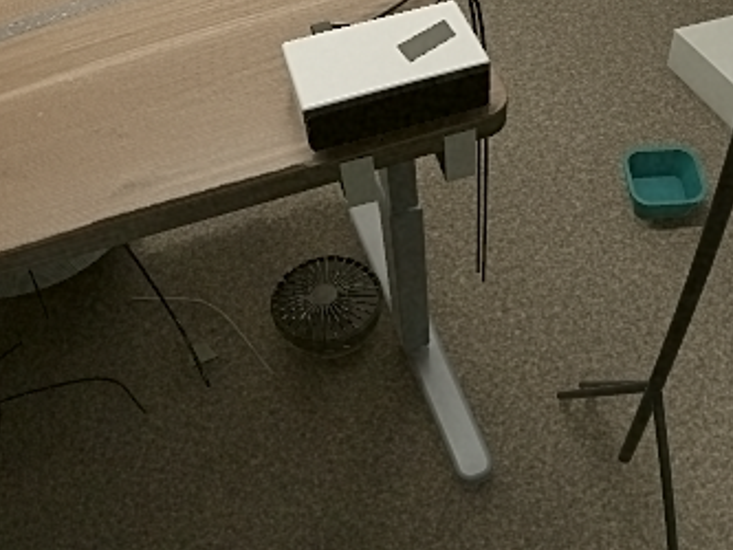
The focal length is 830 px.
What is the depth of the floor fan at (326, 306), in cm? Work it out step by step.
True span ≈ 21.1 cm
Endpoints: (271, 306), (382, 306)
Span in pixels = 382 - 271 = 111 px
Distance = focal length * true span / span in pixels = 830 * 21.1 / 111 = 157.8 cm
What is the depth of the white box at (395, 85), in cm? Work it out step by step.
True span ≈ 8.9 cm
Endpoints: (376, 15), (407, 127)
Span in pixels = sqrt((407 - 376)^2 + (127 - 15)^2) = 116 px
Distance = focal length * true span / span in pixels = 830 * 8.9 / 116 = 63.7 cm
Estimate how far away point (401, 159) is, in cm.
60.4
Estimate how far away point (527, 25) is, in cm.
200.4
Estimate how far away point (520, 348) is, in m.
1.45
